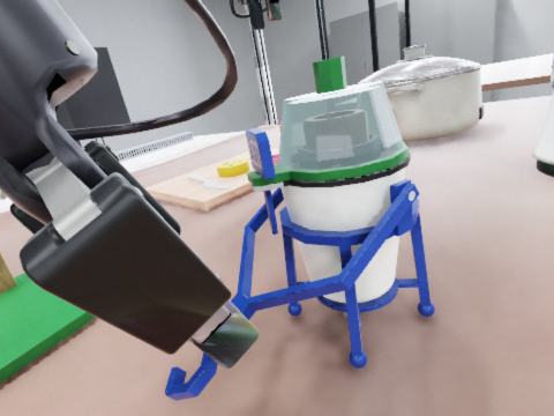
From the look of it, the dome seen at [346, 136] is seventeen centimetres from the camera.
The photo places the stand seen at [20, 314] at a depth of thirty centimetres.
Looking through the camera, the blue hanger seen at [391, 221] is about sixteen centimetres away.
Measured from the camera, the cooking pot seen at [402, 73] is sixty-six centimetres away.
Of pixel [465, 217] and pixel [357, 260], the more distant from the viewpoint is pixel [465, 217].
